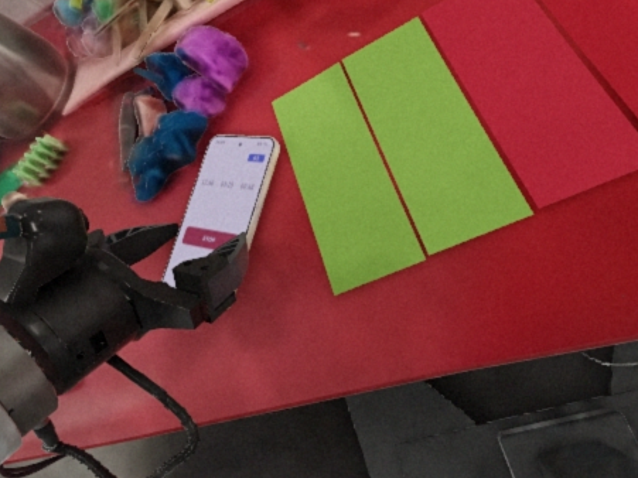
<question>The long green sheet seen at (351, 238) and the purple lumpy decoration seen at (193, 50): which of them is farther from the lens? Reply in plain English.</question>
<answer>It would be the purple lumpy decoration.</answer>
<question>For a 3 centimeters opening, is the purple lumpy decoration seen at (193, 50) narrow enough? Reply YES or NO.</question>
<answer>NO</answer>
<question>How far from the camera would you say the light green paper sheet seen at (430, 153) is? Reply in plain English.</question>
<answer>Its depth is about 30.0 centimeters.</answer>
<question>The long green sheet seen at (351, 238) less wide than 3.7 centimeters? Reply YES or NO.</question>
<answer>NO</answer>
